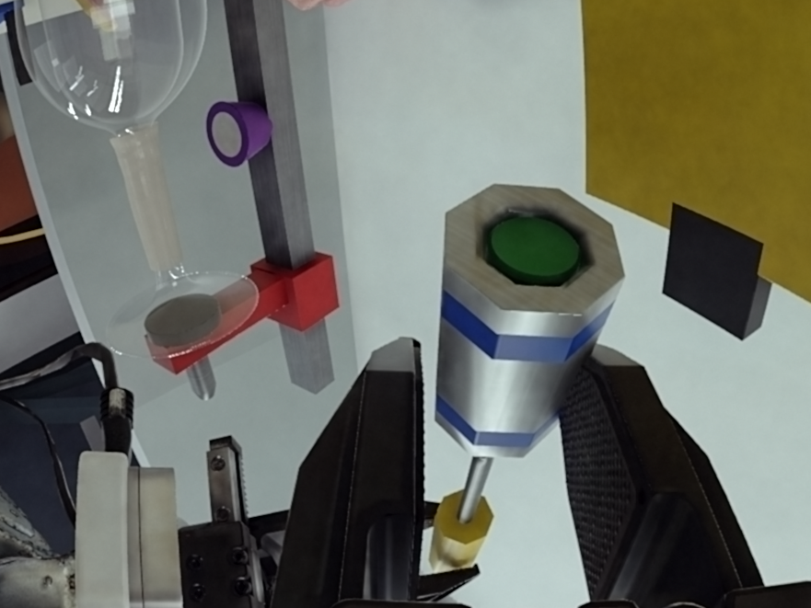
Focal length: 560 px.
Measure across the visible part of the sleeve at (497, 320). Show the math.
True size: about 2.3 cm
Edge pixels: (439, 317), (603, 326)
Size in the image = sqrt((603 - 439)^2 + (326 - 317)^2) = 164 px
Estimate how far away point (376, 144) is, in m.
0.945
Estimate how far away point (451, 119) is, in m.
0.788
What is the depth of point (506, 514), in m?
1.168
